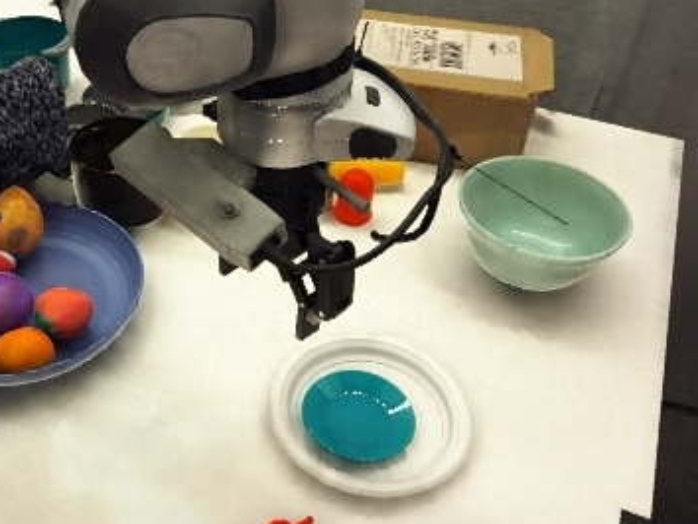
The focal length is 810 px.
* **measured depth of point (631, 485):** 72.3 cm
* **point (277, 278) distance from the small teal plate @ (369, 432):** 21.0 cm
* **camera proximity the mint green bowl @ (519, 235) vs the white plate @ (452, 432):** the white plate
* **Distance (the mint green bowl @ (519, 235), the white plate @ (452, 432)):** 29.0 cm
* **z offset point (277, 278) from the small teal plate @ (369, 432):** 13.6 cm
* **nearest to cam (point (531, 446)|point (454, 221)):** point (531, 446)
